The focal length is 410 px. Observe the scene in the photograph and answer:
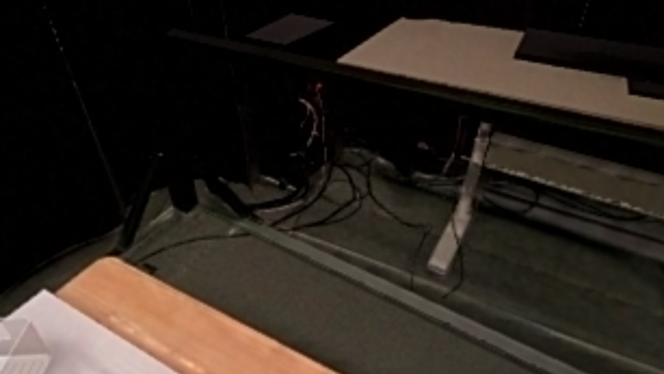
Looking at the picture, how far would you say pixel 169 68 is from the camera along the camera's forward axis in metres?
1.556

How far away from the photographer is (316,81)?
107.0 cm

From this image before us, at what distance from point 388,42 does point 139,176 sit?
1.145 m

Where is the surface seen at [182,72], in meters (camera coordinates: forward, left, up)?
(1.588, 0.590, 0.462)

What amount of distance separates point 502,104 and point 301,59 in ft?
1.693

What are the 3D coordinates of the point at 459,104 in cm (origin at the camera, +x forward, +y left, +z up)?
(92.3, -28.1, 19.2)

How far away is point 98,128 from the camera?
1490mm

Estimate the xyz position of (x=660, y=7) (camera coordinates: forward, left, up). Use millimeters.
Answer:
(1028, -814, 456)

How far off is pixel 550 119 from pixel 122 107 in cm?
143.1

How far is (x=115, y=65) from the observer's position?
145.8cm

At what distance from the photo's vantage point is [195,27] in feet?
4.777

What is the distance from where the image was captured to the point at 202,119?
5.686 ft

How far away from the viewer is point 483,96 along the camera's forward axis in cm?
92.1

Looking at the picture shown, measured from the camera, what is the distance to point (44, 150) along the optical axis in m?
1.333

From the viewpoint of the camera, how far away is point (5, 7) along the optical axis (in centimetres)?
108.9
